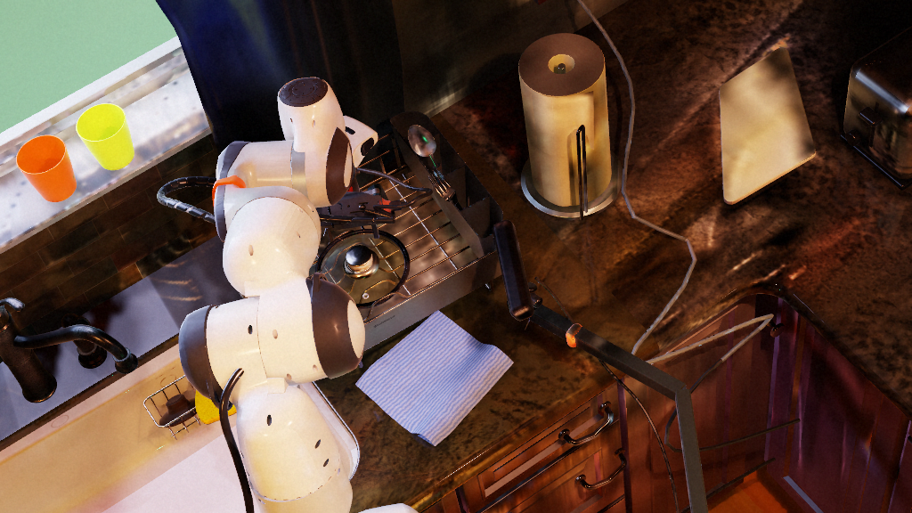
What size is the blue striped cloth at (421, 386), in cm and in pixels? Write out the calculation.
Actual span ≈ 18.8 cm
Edges: (393, 418), (469, 334)
Span in the image = √((469 − 393)² + (418 − 334)²) = 113 px
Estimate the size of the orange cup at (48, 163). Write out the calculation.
Actual span ≈ 10.5 cm
Edges: (29, 139), (72, 194)
Span in the image = √((72 − 29)² + (194 − 139)²) = 70 px
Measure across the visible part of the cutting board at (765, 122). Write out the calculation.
Actual span ≈ 15.2 cm
Edges: (720, 135), (805, 112)
Span in the image = √((805 − 720)² + (135 − 112)²) = 88 px
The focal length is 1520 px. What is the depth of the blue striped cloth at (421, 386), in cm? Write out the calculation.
Depth = focal length × actual span ÷ span in the image = 1520 × 18.8 ÷ 113 = 252.9 cm
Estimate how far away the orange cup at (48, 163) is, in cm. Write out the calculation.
Depth = focal length × actual span ÷ span in the image = 1520 × 10.5 ÷ 70 = 228.0 cm
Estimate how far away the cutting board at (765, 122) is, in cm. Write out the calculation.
Depth = focal length × actual span ÷ span in the image = 1520 × 15.2 ÷ 88 = 262.5 cm
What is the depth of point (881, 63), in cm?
241.9
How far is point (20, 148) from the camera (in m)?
2.308
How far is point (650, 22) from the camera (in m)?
2.792
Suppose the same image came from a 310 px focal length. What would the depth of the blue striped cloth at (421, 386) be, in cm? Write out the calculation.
Depth = focal length × actual span ÷ span in the image = 310 × 18.8 ÷ 113 = 51.6 cm
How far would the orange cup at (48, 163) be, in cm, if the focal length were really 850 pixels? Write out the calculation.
Depth = focal length × actual span ÷ span in the image = 850 × 10.5 ÷ 70 = 127.5 cm
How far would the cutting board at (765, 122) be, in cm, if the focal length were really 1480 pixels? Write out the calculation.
Depth = focal length × actual span ÷ span in the image = 1480 × 15.2 ÷ 88 = 255.6 cm
